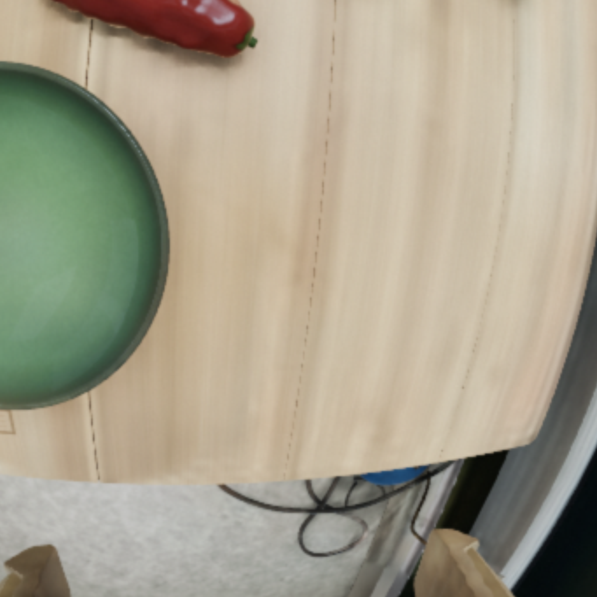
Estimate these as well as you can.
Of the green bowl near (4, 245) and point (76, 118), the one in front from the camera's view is point (76, 118).
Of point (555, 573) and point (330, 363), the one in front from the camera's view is point (330, 363).
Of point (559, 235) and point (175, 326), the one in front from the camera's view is point (175, 326).
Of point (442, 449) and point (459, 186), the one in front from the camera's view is point (459, 186).
